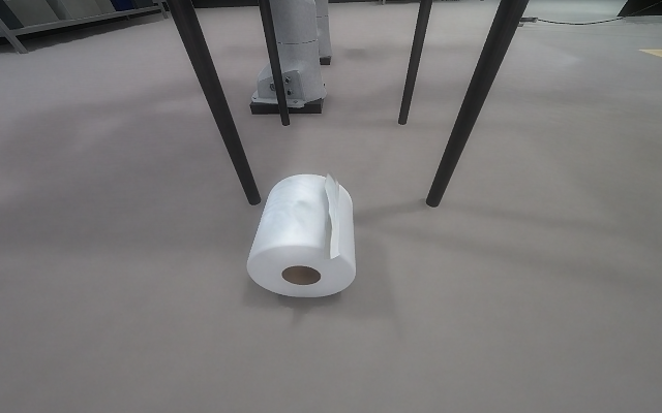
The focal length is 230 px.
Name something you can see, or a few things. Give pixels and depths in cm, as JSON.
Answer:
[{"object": "toilet paper roll", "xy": [313, 236], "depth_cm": 20.7}]

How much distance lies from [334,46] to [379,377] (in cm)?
148.0

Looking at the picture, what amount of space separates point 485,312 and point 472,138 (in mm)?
417

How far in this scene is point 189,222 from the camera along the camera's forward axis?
0.374 metres

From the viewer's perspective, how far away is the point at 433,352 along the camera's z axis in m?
0.235

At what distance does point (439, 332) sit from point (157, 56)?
68.73 inches

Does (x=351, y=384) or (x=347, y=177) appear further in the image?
(x=347, y=177)

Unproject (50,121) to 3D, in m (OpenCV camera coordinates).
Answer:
(-0.842, -0.256, 0.677)

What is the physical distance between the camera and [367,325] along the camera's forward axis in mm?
255

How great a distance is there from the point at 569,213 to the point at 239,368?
20.34 inches

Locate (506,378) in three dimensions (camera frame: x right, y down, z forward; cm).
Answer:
(17.0, 16.7, 21.9)

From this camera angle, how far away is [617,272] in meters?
0.290

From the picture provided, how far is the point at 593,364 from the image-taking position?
224mm

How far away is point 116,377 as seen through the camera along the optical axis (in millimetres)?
229

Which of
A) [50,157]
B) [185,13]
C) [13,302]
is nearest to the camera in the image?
[185,13]

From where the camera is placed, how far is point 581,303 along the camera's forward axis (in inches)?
10.44

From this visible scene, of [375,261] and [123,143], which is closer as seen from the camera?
[375,261]

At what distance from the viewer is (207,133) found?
59.0cm
